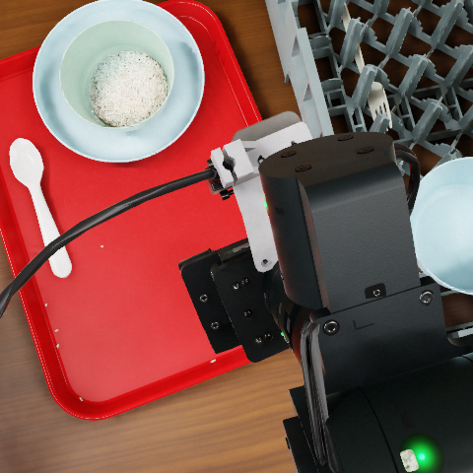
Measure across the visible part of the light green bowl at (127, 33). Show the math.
Real span ≈ 11.8 cm
Edges: (99, 127), (134, 20)
Apparent span = √((134 - 99)² + (127 - 20)²) = 113 px
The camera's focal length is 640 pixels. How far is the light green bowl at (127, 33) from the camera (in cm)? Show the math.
Depth = focal length × real span / apparent span = 640 × 11.8 / 113 = 66.8 cm
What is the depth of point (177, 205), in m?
0.683
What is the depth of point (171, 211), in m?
0.681
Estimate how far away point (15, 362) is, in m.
0.653
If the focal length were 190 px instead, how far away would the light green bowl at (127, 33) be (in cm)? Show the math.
Depth = focal length × real span / apparent span = 190 × 11.8 / 113 = 19.8 cm
